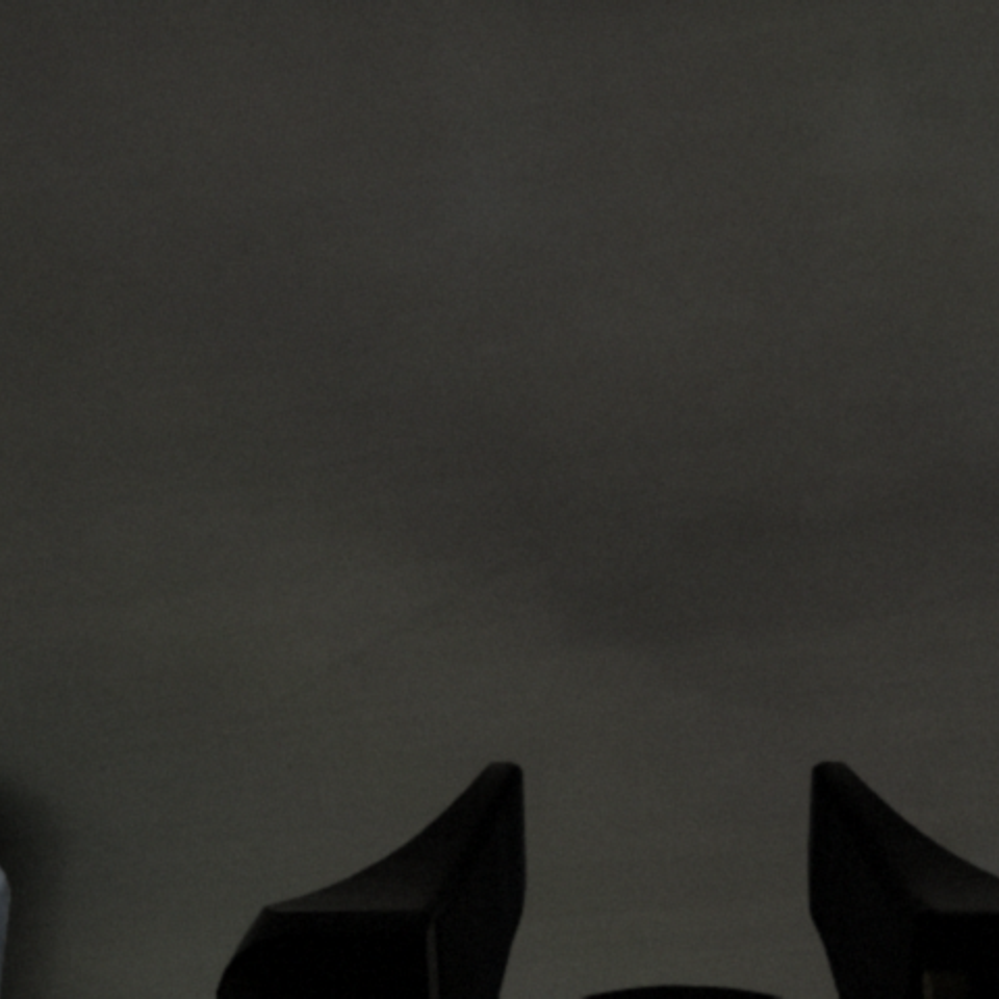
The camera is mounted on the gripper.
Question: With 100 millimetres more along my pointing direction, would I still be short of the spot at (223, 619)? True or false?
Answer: false

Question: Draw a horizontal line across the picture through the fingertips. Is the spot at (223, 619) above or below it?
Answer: In the picture, the spot at (223, 619) is above the fingertips.

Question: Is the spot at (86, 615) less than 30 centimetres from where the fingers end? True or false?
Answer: true

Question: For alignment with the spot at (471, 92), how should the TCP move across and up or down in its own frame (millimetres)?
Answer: It's 31 millimetres to the left and 122 millimetres up.

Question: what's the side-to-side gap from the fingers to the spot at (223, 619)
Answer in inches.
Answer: Something like 3.8 inches to the left.

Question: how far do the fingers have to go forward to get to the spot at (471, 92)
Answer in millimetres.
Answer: Something like 12 millimetres.

